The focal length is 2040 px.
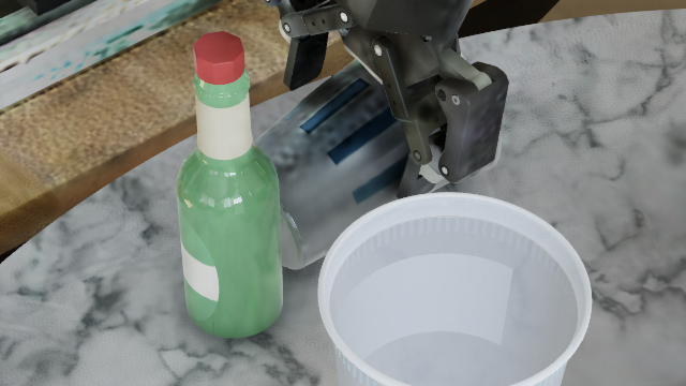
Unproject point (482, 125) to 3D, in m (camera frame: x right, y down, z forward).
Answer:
(0.066, -0.032, 0.959)

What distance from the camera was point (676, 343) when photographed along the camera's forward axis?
1.022 m

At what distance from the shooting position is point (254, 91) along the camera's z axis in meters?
1.196

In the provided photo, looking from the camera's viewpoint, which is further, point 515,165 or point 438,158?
point 515,165

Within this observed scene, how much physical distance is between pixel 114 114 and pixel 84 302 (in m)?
0.168

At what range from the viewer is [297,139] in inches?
40.16

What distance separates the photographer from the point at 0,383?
1001mm

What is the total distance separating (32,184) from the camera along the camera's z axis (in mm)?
1133

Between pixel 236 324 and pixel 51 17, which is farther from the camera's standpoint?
pixel 51 17

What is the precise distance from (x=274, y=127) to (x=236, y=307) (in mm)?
98

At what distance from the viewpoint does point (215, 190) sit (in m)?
0.951

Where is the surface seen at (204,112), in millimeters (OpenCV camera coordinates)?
(-63, -37, 926)

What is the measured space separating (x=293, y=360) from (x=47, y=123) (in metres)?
0.244

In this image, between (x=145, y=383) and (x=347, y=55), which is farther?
(x=347, y=55)

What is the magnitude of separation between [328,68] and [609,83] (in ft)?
0.578

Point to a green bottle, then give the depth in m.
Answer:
[214,229], 0.962 m

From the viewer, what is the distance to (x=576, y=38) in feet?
3.873

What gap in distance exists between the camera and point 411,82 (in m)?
0.976
